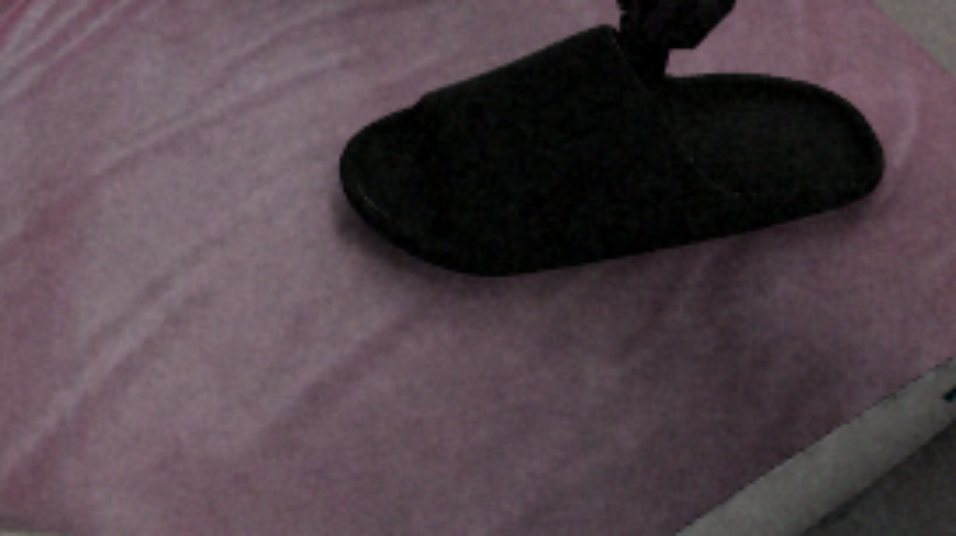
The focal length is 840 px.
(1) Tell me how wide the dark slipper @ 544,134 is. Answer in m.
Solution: 0.106 m
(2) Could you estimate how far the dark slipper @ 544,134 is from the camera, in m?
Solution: 0.358 m.
